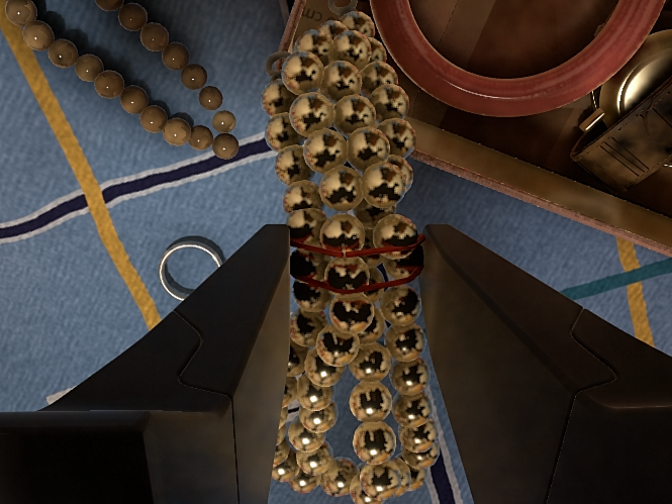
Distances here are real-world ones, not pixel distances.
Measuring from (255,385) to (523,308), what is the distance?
32 millimetres

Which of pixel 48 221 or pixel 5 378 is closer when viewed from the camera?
pixel 48 221

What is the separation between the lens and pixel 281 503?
0.261 meters

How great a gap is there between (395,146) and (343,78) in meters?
0.014

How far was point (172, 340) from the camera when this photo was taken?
0.229ft

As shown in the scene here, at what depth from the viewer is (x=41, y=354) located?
238mm

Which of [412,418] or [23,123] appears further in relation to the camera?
[23,123]

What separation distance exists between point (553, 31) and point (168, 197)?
0.129 m

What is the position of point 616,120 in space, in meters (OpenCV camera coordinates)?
(0.081, -0.038, 0.196)

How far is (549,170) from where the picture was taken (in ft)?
0.706

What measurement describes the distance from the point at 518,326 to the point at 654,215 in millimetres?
164

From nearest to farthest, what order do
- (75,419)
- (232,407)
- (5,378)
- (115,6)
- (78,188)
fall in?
1. (75,419)
2. (232,407)
3. (115,6)
4. (78,188)
5. (5,378)

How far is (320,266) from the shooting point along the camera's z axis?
0.351 ft

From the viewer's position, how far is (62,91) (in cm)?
20.2

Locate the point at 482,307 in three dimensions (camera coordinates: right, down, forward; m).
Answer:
(0.018, 0.007, 0.082)

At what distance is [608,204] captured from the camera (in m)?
0.203

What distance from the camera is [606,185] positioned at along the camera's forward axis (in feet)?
0.660
